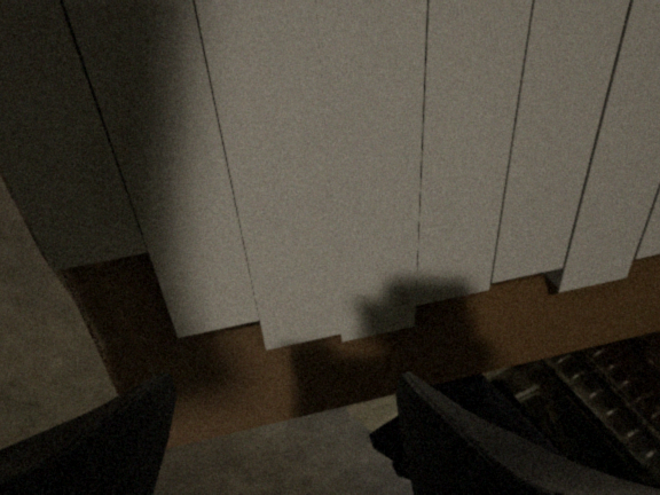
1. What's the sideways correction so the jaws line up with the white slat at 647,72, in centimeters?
15.5 cm right
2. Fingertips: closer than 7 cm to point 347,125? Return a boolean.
false
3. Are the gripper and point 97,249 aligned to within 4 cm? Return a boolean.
false
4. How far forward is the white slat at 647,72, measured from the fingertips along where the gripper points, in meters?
~0.131 m
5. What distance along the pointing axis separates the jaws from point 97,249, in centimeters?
~7.9 cm
